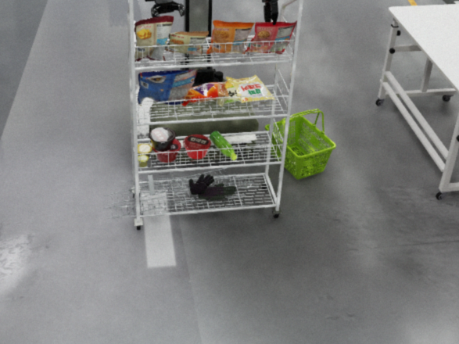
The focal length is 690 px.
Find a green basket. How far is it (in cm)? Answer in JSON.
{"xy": [318, 166], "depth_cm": 373.8}
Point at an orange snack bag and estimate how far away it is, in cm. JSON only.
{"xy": [235, 34], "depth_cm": 283.9}
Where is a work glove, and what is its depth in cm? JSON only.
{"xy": [213, 194], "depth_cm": 341.1}
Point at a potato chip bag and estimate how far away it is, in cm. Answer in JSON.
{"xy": [155, 36], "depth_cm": 279.2}
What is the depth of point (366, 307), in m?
2.981
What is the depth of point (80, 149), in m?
3.926
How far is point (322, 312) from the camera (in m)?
2.954
